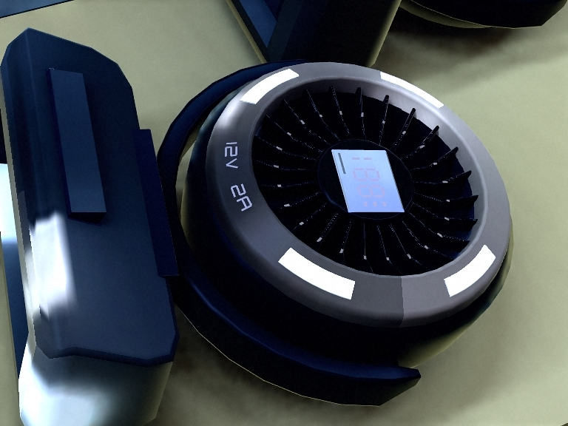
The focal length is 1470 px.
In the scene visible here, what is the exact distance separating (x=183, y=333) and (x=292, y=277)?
113 mm

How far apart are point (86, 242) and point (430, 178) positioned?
0.224 m

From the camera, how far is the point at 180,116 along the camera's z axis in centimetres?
81.2

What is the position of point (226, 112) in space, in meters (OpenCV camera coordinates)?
(-0.031, -0.054, 0.786)

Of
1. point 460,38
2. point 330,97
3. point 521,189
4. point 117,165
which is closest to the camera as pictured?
point 117,165

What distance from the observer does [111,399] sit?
2.352 feet

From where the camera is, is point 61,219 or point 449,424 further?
point 449,424

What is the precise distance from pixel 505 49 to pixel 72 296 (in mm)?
429

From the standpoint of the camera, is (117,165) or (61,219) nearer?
(61,219)

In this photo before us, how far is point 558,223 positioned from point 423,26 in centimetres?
17.3

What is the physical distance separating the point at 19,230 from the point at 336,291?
0.161 metres

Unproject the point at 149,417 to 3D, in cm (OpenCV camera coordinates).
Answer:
(-6.9, 10.5, 75.2)

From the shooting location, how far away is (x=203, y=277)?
29.64 inches

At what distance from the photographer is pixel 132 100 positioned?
79.9 centimetres

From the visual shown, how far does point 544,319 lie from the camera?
877mm

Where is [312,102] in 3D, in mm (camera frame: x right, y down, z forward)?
(16, -61, 809)

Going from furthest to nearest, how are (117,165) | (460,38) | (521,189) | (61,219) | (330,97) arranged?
(460,38) → (521,189) → (330,97) → (117,165) → (61,219)

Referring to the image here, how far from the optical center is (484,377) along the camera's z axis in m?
0.845

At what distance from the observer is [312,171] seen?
2.561ft

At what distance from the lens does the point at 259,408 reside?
2.638 ft

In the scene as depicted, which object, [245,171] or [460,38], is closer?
[245,171]

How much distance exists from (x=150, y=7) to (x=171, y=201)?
227mm

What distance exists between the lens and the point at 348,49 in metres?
0.897
